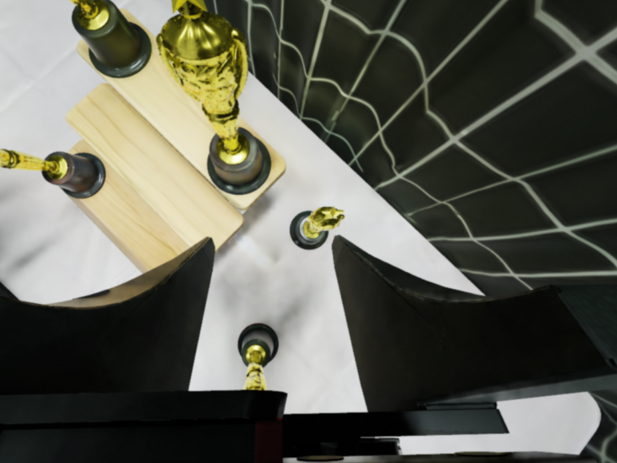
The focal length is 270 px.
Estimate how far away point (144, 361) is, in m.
0.077
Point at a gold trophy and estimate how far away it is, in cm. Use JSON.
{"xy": [324, 218], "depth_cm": 21.8}
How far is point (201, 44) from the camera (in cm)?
9.0
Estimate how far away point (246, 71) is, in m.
0.112
